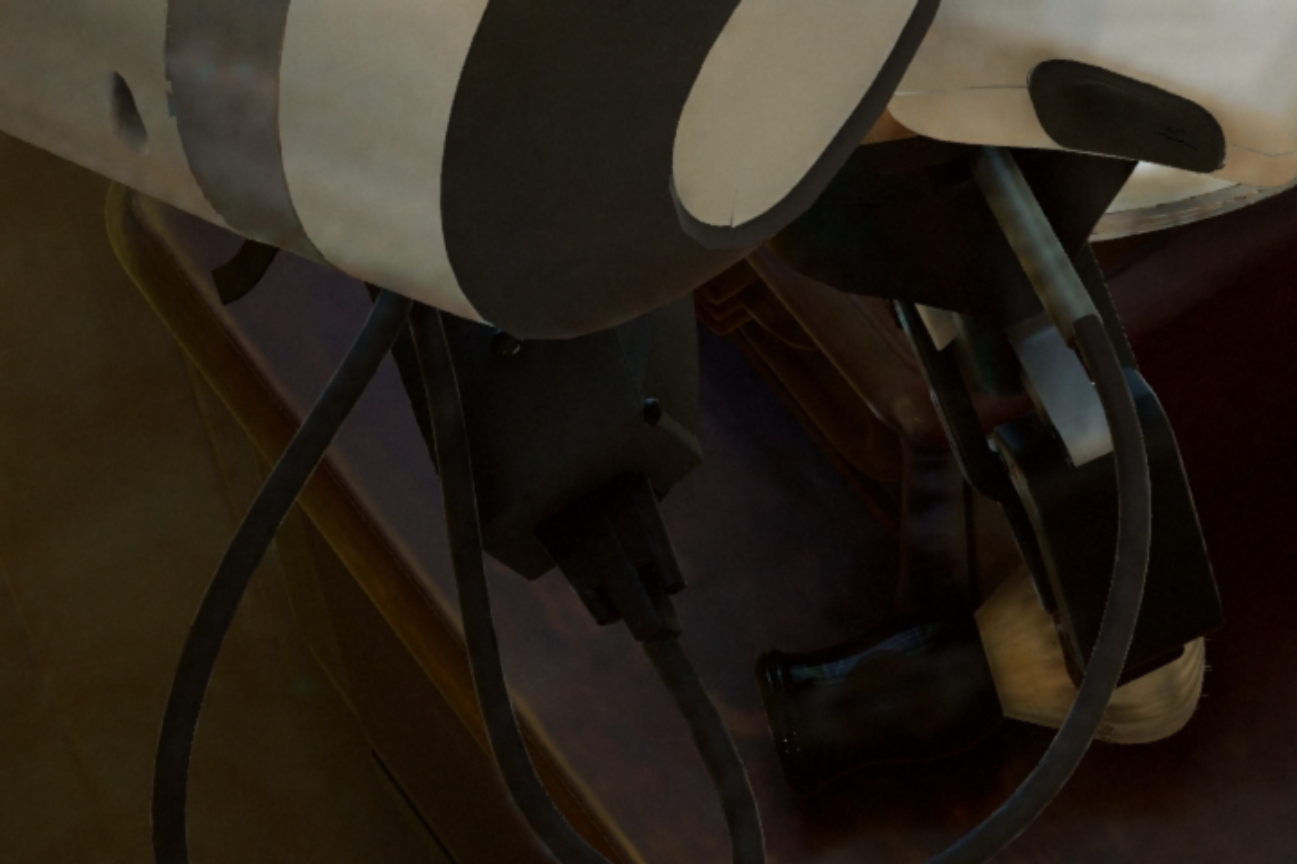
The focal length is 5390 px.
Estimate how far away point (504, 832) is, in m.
1.425
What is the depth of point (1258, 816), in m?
1.288
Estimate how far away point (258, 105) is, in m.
0.733
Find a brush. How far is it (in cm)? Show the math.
Position in the image: (870, 718)
Edges: (891, 615), (939, 758)
Apparent span = sqrt((939 - 891)^2 + (758 - 615)^2) = 151 px
Real span ≈ 3.6 cm
Distance = focal length * real span / apparent span = 5390 * 3.6 / 151 = 128.5 cm
